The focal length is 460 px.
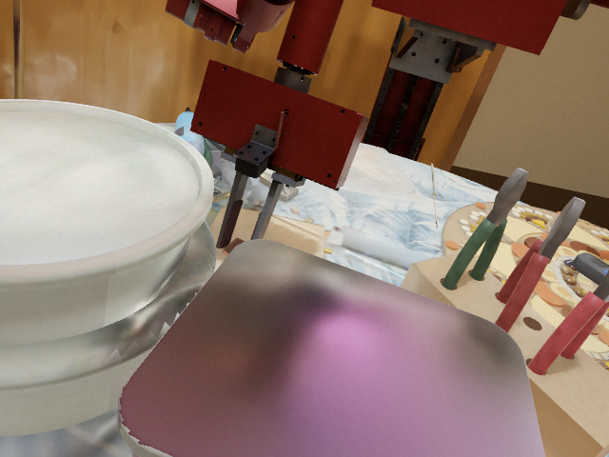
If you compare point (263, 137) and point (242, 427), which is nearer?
point (242, 427)

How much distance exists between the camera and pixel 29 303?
9.52 inches

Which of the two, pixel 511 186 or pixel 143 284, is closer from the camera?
pixel 143 284

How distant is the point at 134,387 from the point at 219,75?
31.9 cm

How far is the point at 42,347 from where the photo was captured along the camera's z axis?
0.264 m

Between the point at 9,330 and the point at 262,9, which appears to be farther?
the point at 262,9

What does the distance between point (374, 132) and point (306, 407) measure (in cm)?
101.7

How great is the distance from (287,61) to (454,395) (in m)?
0.317

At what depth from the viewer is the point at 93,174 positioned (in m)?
0.321

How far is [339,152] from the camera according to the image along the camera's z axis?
427 millimetres

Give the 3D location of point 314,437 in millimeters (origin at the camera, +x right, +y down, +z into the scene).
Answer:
(5, 103, 225)

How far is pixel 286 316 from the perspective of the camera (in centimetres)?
29.2

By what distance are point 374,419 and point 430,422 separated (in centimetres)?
3.3

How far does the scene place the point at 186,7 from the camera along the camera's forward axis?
24.04 inches

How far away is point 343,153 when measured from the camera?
42.6 centimetres

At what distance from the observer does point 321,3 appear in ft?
1.352

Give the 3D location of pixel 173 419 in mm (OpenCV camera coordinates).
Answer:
(-62, 90, 214)
